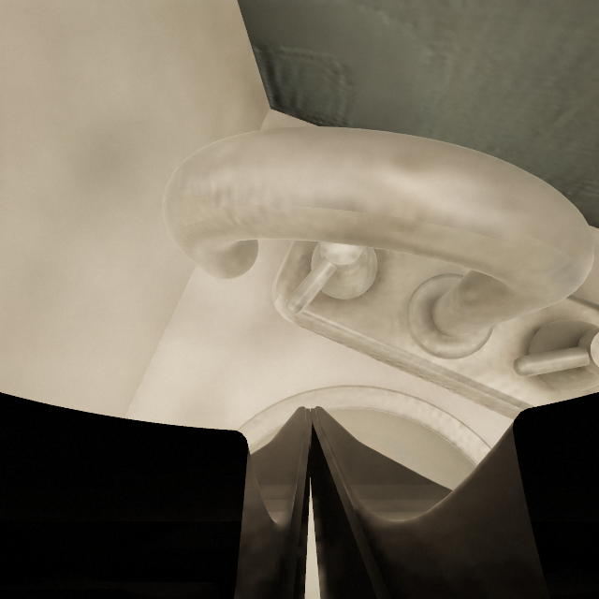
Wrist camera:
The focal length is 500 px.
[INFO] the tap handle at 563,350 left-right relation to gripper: right
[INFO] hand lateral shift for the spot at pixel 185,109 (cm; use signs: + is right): -4.3
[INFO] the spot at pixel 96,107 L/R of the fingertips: left
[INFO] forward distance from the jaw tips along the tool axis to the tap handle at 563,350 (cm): 4.6
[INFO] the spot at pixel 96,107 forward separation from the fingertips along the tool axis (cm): 6.3
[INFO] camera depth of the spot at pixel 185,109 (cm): 18.2
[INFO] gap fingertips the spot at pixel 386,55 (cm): 13.2
